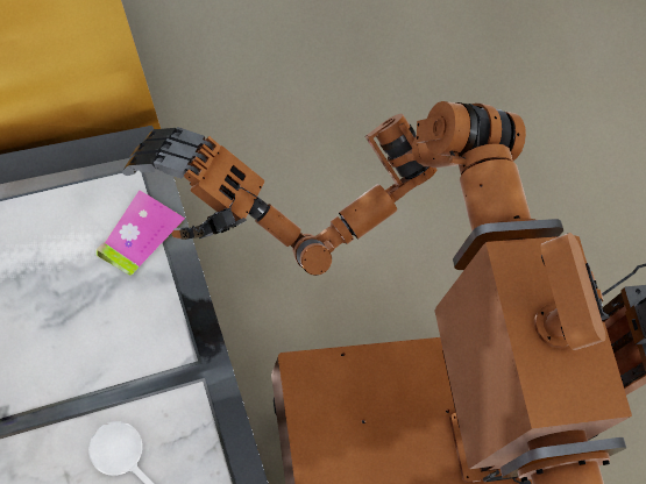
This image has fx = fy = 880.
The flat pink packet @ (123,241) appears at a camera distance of 220 cm.
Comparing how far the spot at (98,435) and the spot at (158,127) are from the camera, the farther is the spot at (158,127).
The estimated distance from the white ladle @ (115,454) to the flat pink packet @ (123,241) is 53 cm.
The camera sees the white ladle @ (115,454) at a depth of 198 cm.
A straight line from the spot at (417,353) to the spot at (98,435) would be 81 cm long.
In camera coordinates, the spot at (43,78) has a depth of 243 cm.
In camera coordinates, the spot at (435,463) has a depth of 214 cm.
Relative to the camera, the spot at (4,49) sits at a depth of 245 cm.
